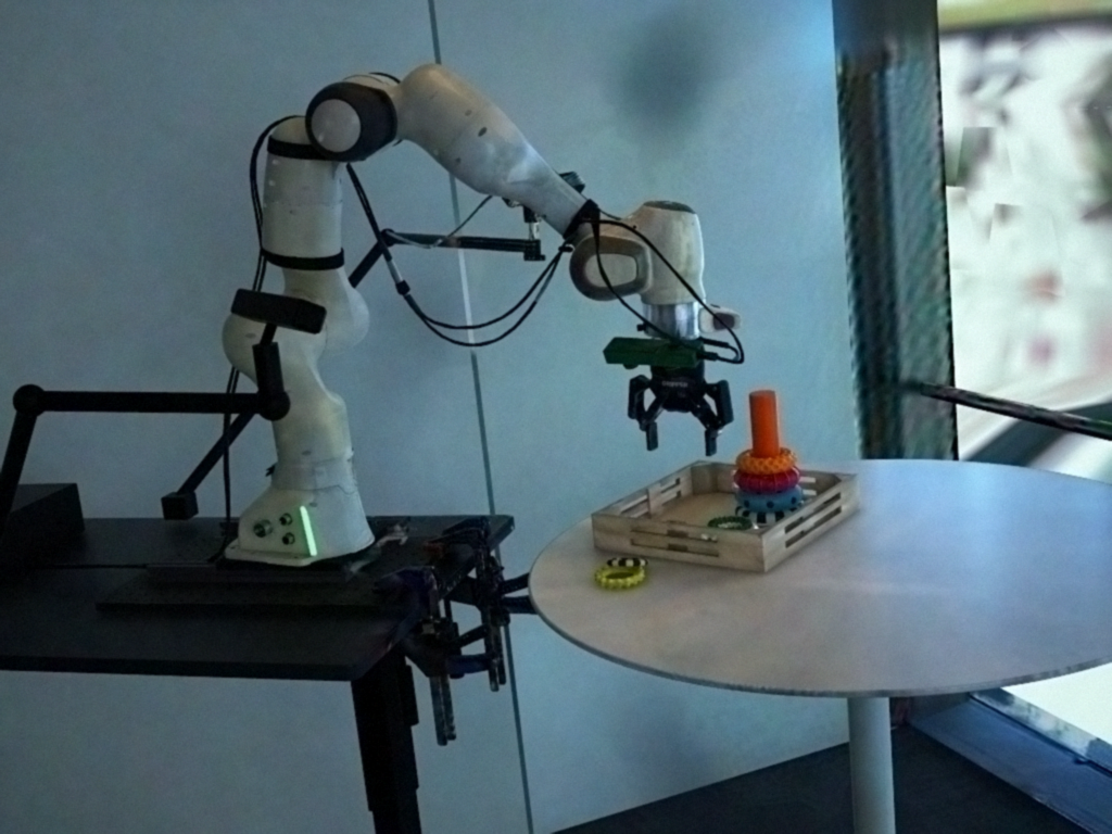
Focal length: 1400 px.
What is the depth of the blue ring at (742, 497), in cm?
203.4
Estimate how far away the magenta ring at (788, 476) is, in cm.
203.6
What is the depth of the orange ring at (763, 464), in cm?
203.2
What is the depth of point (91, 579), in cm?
221.9
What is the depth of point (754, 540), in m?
1.875
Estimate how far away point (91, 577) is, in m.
2.231
